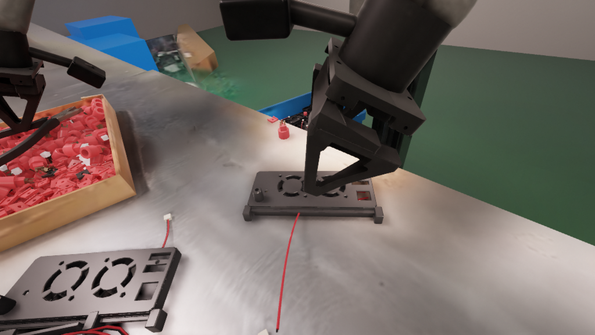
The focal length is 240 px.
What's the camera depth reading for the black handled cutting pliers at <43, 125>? Seen from the camera, the black handled cutting pliers at <43, 125> lies at a depth of 35.9 cm.
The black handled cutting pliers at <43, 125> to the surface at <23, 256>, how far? In the real scene, the black handled cutting pliers at <43, 125> and the surface at <23, 256> are separated by 21.7 cm, point to point.
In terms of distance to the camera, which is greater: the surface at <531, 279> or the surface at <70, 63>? In this photo, of the surface at <531, 279> and the surface at <70, 63>, the more distant one is the surface at <70, 63>.
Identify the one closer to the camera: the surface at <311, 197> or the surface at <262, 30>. Of the surface at <311, 197> and the surface at <262, 30>, the camera is closer to the surface at <262, 30>.
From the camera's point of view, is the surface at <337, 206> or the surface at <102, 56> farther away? Between the surface at <102, 56> and the surface at <337, 206>, the greater distance from the camera belongs to the surface at <102, 56>.
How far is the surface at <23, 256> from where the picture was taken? The camera is separated from the surface at <23, 256> by 24.5 cm.
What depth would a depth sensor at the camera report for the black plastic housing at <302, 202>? The camera sees the black plastic housing at <302, 202> at a depth of 25.1 cm.
